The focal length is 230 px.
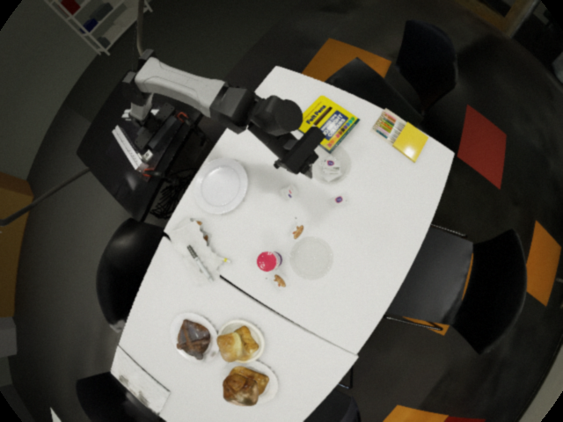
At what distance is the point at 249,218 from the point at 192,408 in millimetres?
773

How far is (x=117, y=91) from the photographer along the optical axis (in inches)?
35.40

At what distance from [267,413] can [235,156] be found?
89.8 cm

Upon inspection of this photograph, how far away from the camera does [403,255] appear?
61.6 centimetres

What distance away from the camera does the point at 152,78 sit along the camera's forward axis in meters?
0.343

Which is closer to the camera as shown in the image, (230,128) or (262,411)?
(230,128)

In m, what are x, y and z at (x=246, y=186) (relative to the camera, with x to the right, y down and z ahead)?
(-0.107, -0.075, 0.702)

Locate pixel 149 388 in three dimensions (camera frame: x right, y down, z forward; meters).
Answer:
(-0.529, 0.713, 0.624)

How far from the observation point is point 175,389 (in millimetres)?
622

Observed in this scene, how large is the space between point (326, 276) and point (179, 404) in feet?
2.531

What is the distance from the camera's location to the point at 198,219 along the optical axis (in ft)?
2.347

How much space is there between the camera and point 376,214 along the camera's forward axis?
0.648 meters

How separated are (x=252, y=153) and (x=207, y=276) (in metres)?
0.417

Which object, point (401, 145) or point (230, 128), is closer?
point (230, 128)

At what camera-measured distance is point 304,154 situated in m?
0.388

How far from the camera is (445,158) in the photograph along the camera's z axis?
0.644 m
